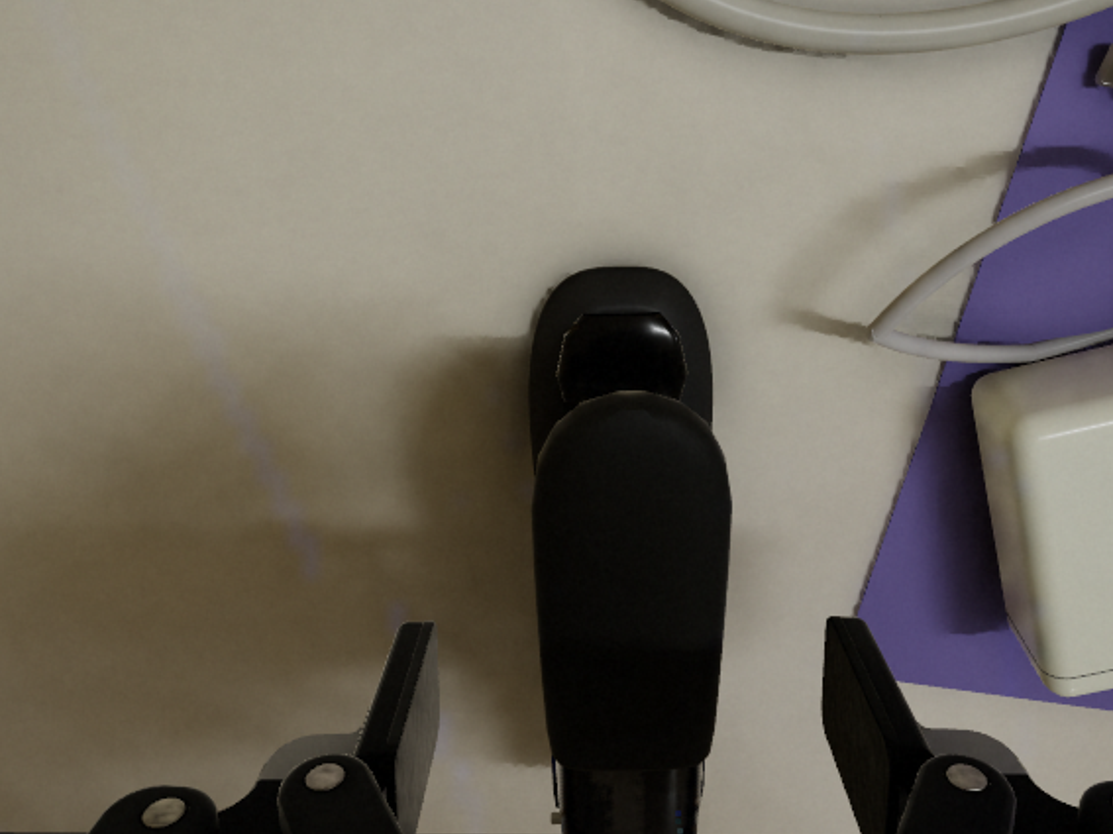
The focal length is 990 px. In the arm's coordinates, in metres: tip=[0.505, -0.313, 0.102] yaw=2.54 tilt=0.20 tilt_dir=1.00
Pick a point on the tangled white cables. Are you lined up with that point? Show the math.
Tangled white cables: pixel (884, 34)
Where the gripper would land: (628, 633)
Offset right in the picture ≈ 0.044 m
Offset up in the picture ≈ 0.103 m
Picture right, in the arm's axes = (cos(yaw), sin(yaw)) = (cos(2.54), sin(2.54)) = (-0.824, 0.566)
Picture up, in the arm's axes = (-sin(yaw), cos(yaw)) = (-0.566, -0.824)
Move = offset right × picture right + offset up × picture up = 0.044 × (-0.824, 0.566) + 0.103 × (-0.566, -0.824) = (-0.095, -0.060) m
Target = tip + move = (0.505, -0.313) + (-0.095, -0.060) = (0.410, -0.373) m
Length of the move = √((-0.095)² + (-0.060)²) = 0.112 m
Lined up (within 0.02 m)? 0.112 ≥ 0.02, so no
